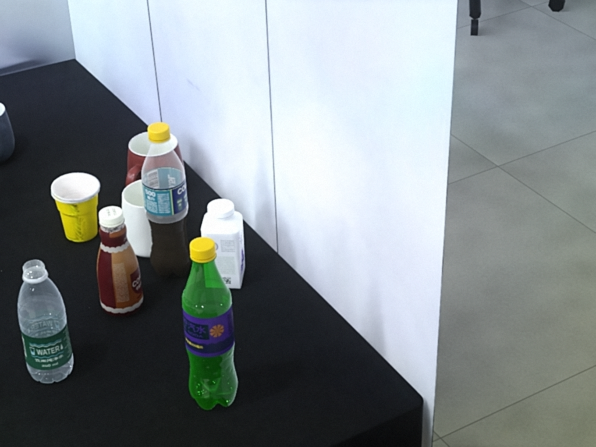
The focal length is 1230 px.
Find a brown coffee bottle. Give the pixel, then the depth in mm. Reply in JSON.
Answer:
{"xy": [117, 298], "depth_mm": 1723}

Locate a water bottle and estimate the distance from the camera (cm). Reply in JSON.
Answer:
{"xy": [48, 302], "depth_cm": 156.5}

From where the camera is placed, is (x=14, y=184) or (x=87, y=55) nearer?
(x=14, y=184)

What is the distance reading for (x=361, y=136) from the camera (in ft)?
5.04

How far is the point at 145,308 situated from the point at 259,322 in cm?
16.9

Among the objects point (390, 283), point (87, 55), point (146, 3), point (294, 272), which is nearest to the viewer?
point (390, 283)

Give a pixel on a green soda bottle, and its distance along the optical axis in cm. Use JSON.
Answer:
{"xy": [221, 385], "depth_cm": 155.5}

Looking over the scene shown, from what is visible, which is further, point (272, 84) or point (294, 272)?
point (294, 272)

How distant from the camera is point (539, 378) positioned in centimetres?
274.8

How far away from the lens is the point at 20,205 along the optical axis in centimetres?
199.9

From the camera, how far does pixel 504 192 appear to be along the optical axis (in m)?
3.39

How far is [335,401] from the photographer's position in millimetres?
1592

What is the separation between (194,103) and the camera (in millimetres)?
1990

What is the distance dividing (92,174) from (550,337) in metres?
1.27

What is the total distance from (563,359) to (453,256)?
462mm

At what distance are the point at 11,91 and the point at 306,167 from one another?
2.817ft

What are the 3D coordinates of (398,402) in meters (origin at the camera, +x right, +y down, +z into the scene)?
(0.129, 0.231, 1.587)

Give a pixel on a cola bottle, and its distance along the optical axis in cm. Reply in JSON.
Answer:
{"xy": [158, 183], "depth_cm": 172.1}

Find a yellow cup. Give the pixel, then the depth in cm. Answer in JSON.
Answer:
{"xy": [80, 213], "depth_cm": 187.1}

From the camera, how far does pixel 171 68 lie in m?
2.03

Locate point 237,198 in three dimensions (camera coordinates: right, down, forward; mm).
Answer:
(-96, -40, 1953)

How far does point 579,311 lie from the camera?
116.02 inches
